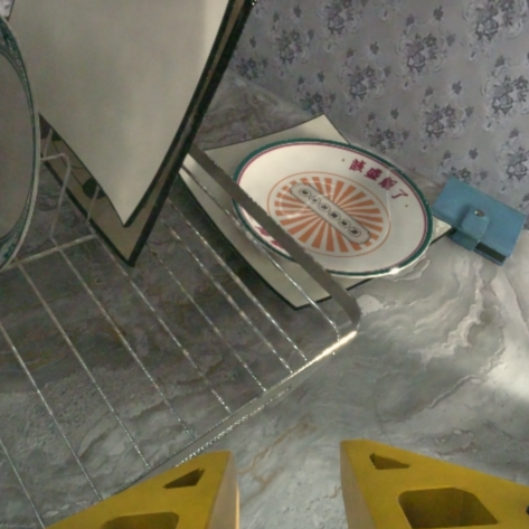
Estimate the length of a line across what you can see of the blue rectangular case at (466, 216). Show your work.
Real size: about 9.6 cm
Edges: (435, 200), (516, 242)
Size in pixels = sqrt((516 - 435)^2 + (242 - 200)^2) = 91 px
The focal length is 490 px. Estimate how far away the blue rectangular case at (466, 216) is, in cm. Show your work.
Distance = focal length * real size / size in pixels = 490 * 9.6 / 91 = 51.7 cm
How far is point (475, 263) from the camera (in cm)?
51.2
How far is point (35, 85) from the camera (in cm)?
37.1
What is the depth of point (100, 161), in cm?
33.2
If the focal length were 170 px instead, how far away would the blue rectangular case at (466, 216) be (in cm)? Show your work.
Distance = focal length * real size / size in pixels = 170 * 9.6 / 91 = 17.9 cm
